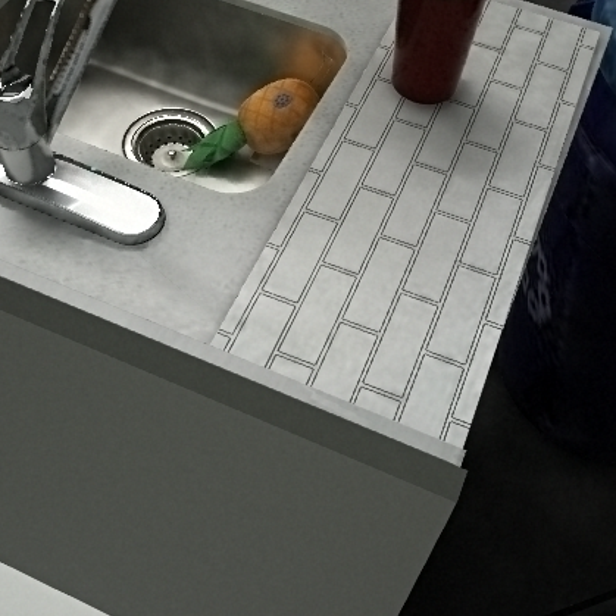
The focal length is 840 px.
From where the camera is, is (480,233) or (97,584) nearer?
(480,233)

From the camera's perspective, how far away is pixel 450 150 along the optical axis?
822mm

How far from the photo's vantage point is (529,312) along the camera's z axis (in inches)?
57.26

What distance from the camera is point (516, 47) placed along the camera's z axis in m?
0.912

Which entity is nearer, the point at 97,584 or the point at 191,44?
the point at 191,44

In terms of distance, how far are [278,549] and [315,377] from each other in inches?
6.83

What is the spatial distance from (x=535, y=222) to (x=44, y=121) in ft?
1.470

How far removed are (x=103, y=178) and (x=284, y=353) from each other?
243 mm

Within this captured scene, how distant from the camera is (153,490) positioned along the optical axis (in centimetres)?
76.4

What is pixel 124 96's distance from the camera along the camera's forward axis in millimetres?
1065

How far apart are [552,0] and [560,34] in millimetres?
1622

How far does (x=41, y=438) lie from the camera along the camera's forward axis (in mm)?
783

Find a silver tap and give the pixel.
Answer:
(18, 162)

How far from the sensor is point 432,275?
0.737 m

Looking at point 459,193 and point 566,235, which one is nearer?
point 459,193

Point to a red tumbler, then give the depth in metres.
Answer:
[446, 19], 0.759 metres

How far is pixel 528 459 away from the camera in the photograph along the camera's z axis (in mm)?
1603

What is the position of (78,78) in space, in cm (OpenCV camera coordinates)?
(-20.4, -20.4, 74.9)

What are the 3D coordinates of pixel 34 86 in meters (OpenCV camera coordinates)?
(-0.228, -0.185, 0.701)
